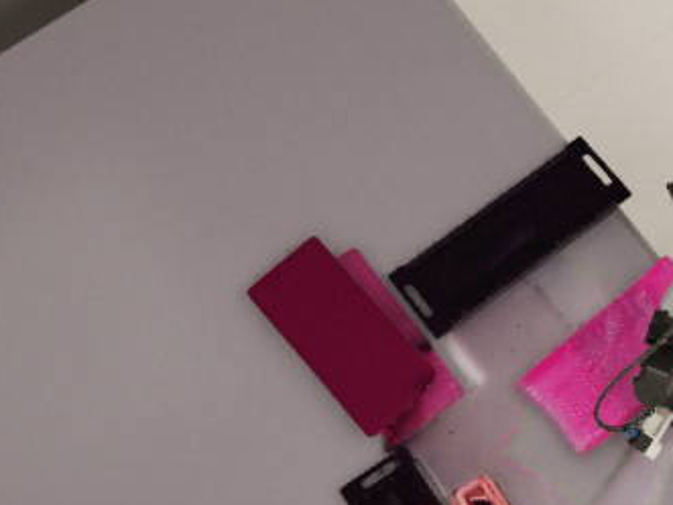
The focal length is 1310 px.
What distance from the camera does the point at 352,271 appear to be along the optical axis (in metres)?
2.471

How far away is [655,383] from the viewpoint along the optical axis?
2121 mm

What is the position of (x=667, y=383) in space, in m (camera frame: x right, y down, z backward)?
(0.538, 0.213, -2.125)

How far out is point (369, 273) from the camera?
2.466 meters

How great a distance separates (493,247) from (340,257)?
28.8 cm

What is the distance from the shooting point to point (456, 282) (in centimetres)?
243.8

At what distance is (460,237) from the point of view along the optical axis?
2466 mm

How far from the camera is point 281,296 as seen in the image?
2.451m

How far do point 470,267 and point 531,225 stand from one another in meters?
0.141

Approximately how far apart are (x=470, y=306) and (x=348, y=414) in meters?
0.299

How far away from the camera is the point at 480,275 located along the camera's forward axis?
2.435m

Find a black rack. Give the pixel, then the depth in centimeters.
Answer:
(470, 259), 244.8 centimeters

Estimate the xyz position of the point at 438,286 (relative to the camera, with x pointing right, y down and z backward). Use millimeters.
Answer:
(189, 62, -2441)

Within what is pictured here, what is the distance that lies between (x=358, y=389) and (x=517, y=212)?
450mm

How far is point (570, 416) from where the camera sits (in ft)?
7.590
